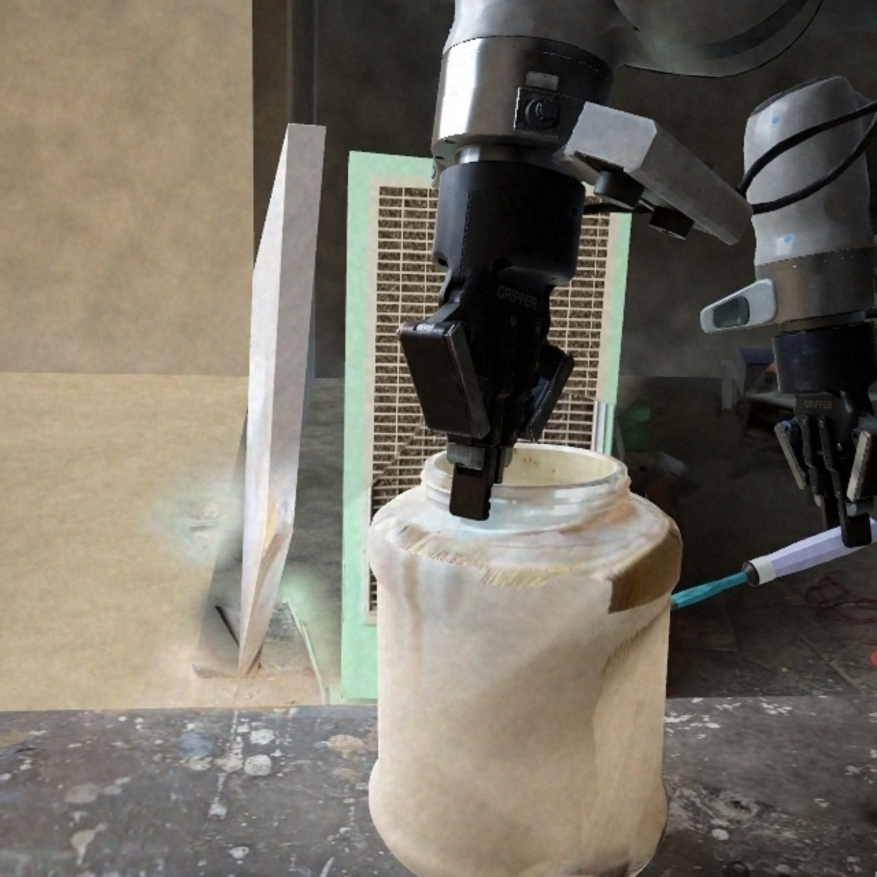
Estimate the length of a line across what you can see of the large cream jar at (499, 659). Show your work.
Actual span ≈ 15.7 cm
Edges: (378, 659), (667, 659)
Span in the image = 667 - 378 = 289 px
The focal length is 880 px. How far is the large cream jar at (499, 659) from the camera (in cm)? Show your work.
Depth = focal length * actual span / span in the image = 880 * 15.7 / 289 = 47.8 cm
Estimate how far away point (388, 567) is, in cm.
46.5
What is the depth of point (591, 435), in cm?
182.5
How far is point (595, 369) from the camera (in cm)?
179.5
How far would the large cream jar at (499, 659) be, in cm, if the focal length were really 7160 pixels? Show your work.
Depth = focal length * actual span / span in the image = 7160 * 15.7 / 289 = 389.0 cm
